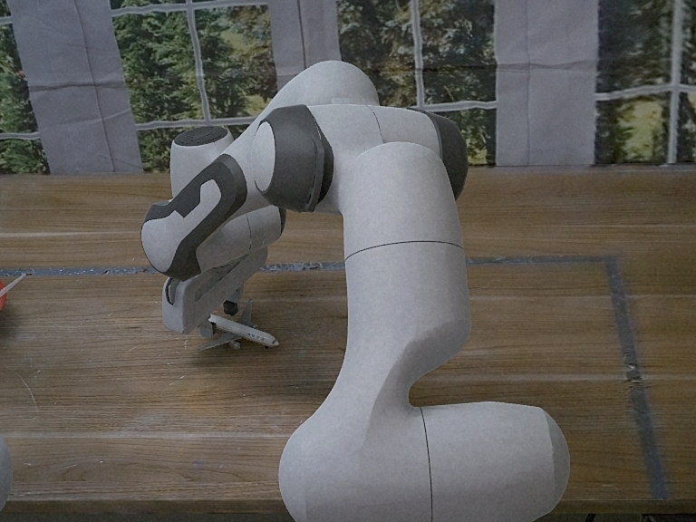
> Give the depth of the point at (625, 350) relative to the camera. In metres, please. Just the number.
1.94
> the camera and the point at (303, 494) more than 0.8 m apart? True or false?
True
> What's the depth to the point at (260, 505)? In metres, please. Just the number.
1.74
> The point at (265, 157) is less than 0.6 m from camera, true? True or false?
False
